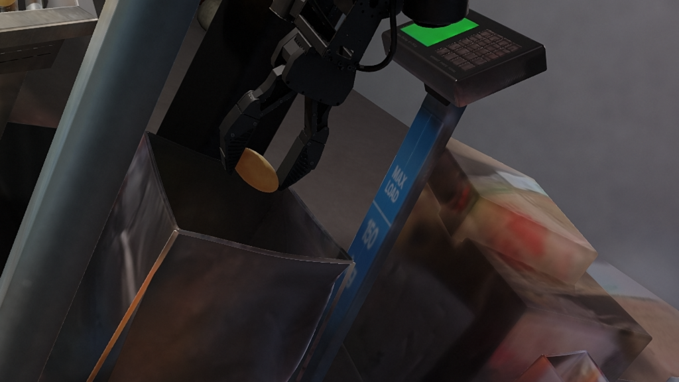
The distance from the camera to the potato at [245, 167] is 32 in.
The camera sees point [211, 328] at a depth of 32 in.
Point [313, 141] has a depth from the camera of 33 in.
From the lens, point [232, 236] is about 42 in away.
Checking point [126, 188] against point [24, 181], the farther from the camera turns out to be point [24, 181].
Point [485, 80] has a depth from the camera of 34 in.
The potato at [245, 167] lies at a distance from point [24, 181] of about 28 in.
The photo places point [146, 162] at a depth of 34 in.
